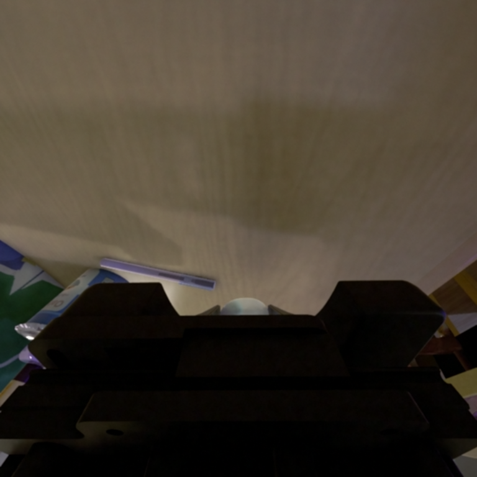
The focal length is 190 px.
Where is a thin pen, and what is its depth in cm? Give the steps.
Location: (115, 265)
Edges: (100, 261), (179, 278)
Span in pixels = √((179 - 100)² + (278 - 261)²) = 81 px
Real span ≈ 9.8 cm
Depth = focal length · real span / span in pixels = 190 · 9.8 / 81 = 23.0 cm
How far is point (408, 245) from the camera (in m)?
0.15
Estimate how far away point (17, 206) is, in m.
0.20
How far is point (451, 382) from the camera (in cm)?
24.0
